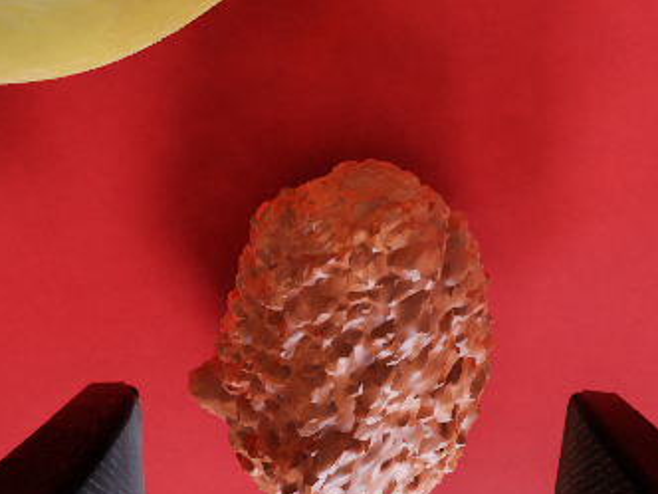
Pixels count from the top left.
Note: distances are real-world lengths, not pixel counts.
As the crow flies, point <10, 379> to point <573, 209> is 3.9 inches.
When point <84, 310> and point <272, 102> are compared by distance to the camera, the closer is point <272, 102>.
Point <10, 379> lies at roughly 6.3 inches from the camera.
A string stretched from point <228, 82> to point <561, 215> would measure 1.9 inches.
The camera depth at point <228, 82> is 4.6 inches.
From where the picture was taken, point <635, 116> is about 4.5 inches away.
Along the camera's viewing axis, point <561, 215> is 5.0 inches out.
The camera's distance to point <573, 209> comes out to 5.0 inches.
